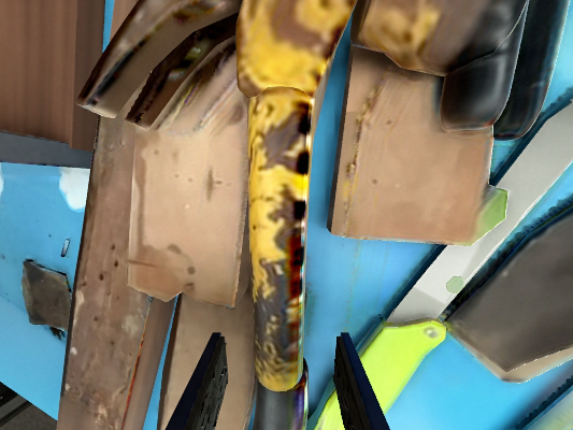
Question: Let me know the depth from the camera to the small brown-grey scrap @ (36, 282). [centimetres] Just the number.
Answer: 17.8

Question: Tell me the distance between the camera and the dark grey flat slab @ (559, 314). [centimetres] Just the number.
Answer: 9.7

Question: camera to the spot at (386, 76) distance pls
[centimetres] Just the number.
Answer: 9.3

